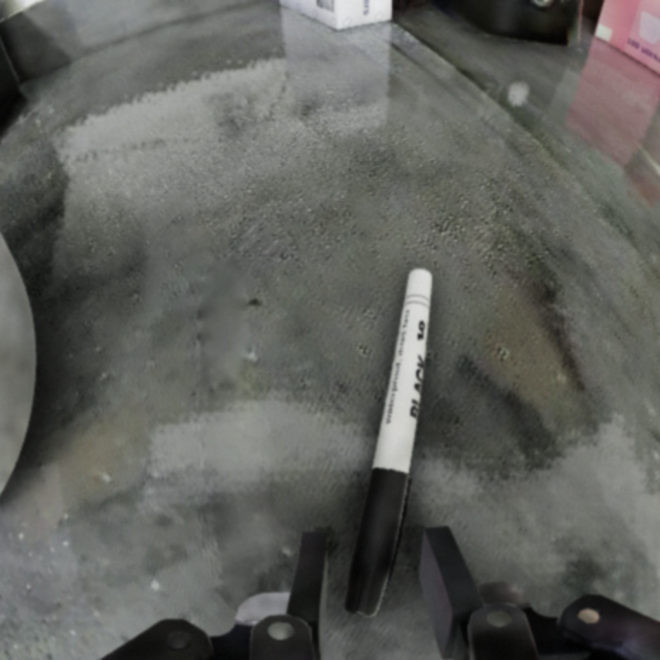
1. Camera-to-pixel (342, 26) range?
Approximately 310 mm.
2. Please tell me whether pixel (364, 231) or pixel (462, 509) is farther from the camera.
Pixel (364, 231).
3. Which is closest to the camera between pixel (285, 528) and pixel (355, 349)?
Pixel (285, 528).
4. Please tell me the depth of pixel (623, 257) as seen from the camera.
Approximately 168 mm.
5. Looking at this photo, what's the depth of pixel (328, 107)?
Approximately 236 mm.
